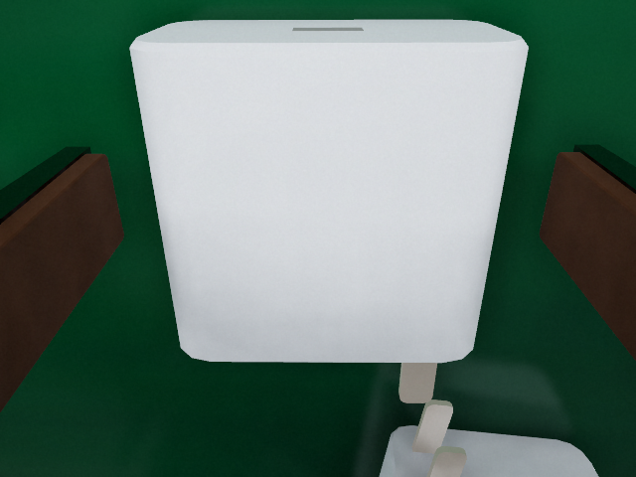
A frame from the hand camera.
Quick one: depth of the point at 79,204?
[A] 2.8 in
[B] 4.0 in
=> A
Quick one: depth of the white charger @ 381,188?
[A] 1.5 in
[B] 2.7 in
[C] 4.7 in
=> B
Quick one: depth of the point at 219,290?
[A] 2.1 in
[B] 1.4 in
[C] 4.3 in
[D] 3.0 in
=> D
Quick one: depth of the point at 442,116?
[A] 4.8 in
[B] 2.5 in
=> B
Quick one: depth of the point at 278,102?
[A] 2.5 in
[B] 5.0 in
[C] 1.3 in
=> A
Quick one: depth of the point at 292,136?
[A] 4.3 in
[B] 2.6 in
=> B
